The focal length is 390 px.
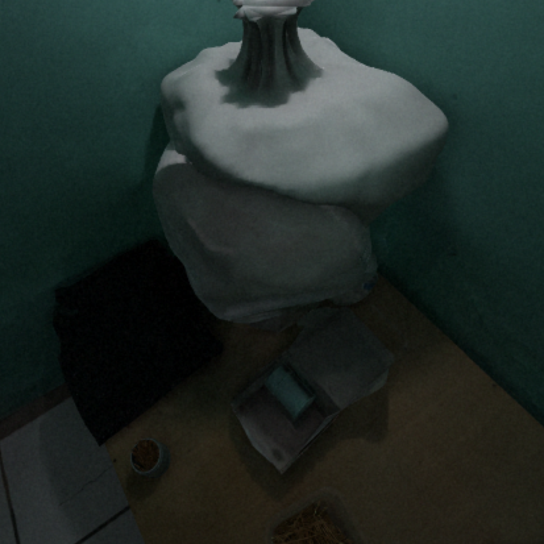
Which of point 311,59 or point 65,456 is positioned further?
point 65,456

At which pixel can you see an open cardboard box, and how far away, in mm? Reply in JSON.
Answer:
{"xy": [347, 362], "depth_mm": 659}

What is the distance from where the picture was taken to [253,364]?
720 millimetres

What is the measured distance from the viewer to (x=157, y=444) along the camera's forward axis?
0.604m

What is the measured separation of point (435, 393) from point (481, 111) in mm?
445

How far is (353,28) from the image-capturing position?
0.520 m

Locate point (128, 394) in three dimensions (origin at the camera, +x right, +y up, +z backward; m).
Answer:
(-0.255, -0.196, -0.674)

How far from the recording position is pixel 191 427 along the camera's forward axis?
670 mm

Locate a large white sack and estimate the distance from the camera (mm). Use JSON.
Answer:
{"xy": [262, 104], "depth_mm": 427}

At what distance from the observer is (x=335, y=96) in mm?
426

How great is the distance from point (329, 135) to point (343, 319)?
0.361 metres

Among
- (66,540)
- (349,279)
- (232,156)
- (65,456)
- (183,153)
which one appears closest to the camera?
(232,156)

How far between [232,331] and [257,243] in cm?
31.5

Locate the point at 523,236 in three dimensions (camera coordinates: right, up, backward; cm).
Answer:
(29.2, 5.3, -51.0)

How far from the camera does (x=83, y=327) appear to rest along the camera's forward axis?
694 mm

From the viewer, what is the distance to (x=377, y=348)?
2.215ft

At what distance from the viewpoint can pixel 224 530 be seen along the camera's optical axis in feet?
1.993

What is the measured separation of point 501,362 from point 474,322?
0.241 ft

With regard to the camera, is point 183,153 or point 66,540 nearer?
point 183,153
